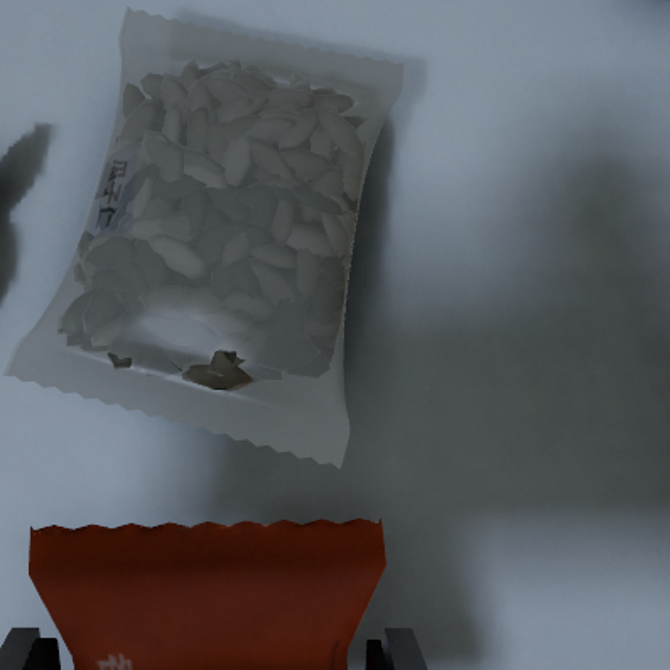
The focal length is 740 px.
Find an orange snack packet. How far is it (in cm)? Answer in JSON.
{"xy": [137, 601], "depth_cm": 10.4}
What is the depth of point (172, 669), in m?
0.096
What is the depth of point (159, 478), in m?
0.160
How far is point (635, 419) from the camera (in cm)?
16.2
